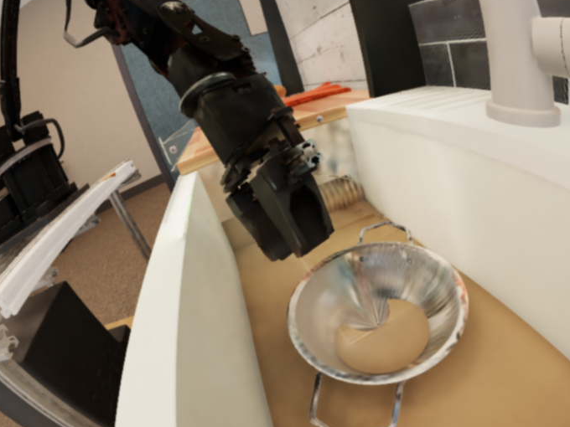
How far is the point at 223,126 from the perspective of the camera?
136mm

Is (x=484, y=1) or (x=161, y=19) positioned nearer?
(x=484, y=1)

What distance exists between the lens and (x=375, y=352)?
0.427 ft

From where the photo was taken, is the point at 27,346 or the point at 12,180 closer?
the point at 27,346

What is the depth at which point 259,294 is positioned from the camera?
0.207m

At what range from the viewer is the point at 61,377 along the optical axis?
8.01 inches

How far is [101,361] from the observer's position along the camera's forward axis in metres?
0.293

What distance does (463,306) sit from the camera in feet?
0.352

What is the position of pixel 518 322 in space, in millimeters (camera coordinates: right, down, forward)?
(133, 60, 104)

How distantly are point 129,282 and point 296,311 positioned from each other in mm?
1233

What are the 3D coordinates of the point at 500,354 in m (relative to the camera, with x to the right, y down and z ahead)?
(0.112, 0.071, 0.095)

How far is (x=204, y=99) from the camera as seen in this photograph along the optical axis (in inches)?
5.30

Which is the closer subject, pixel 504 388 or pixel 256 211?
pixel 504 388

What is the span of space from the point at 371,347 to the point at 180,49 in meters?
0.203

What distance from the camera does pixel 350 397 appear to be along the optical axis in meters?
0.110

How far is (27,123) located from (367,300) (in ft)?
1.475

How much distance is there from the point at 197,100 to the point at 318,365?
15.0cm
